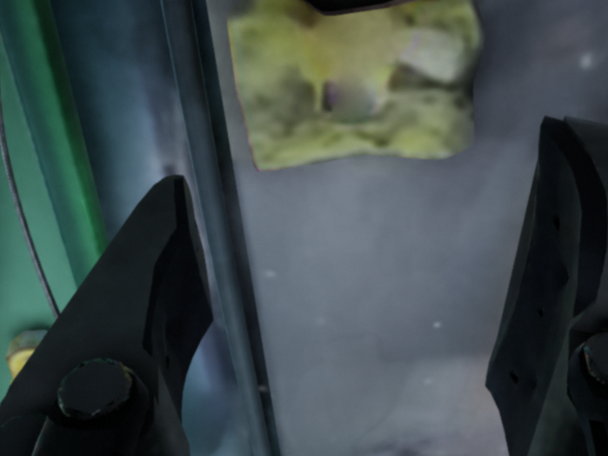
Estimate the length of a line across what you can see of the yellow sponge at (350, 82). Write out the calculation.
Actual size ≈ 4.2 cm
Opposite edges: (234, 82), (472, 82)
Apparent size = 472 - 234 = 238 px
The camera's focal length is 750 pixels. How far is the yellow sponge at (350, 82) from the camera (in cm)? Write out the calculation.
Distance from the camera = focal length * actual size / apparent size = 750 * 4.2 / 238 = 13.2 cm
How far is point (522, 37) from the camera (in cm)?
14.3
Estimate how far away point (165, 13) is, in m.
0.135
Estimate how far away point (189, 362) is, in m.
0.118
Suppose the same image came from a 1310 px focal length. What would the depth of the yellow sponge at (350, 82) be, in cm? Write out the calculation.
Distance from the camera = focal length * actual size / apparent size = 1310 * 4.2 / 238 = 23.1 cm
